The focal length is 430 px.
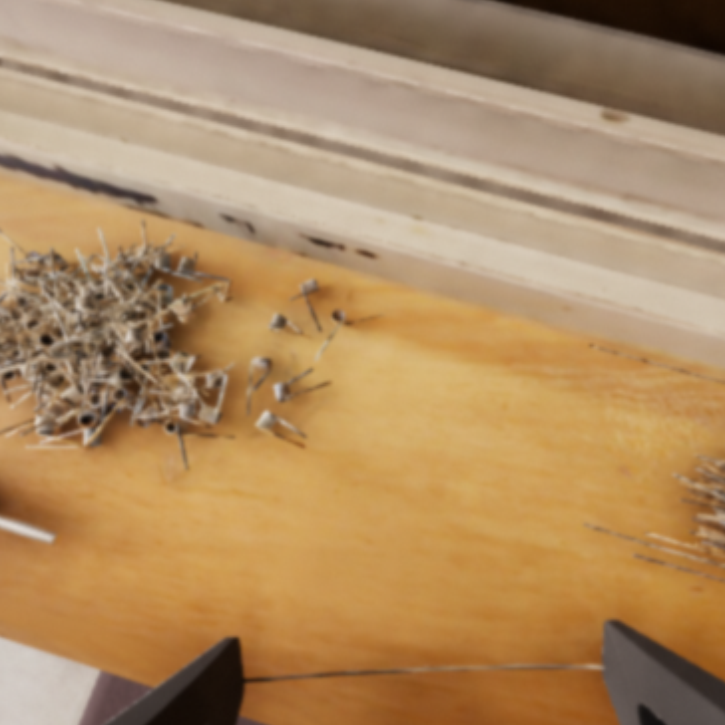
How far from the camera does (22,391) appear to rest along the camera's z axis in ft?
0.451

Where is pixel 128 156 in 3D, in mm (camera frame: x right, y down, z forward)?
(-74, -67, 152)

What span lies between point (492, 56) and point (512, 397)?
87 millimetres

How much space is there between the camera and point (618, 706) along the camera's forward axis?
81 mm

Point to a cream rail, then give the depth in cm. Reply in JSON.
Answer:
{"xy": [275, 92], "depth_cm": 11.0}

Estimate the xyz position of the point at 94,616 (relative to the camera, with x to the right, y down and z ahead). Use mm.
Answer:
(-66, 65, 120)

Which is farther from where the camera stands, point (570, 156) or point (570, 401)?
point (570, 401)

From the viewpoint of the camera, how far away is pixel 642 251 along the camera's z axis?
0.110 m

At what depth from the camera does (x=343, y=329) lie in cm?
13.1

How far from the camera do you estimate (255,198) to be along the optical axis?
14.3 centimetres

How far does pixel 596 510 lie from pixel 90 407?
14.1 centimetres

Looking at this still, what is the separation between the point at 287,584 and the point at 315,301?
7.9 centimetres

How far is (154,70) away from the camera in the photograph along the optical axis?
119 millimetres

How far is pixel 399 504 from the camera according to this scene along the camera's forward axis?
0.116 metres

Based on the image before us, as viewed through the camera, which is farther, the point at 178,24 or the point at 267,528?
the point at 267,528

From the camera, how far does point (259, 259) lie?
0.139m

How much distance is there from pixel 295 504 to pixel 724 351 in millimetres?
122
